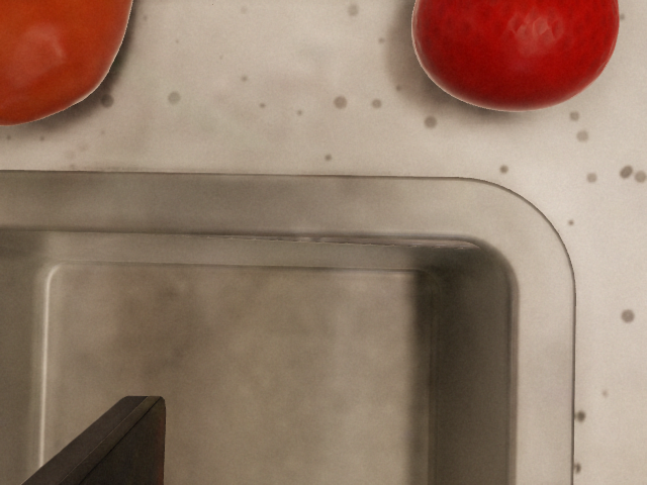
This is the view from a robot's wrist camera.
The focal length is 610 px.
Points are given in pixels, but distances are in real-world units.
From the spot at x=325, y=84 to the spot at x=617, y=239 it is 7.9 centimeters.
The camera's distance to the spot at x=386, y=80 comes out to 14.8 centimeters.
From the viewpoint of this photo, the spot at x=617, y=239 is 14.4 centimeters away.
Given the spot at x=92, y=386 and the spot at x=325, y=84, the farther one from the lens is the spot at x=92, y=386.
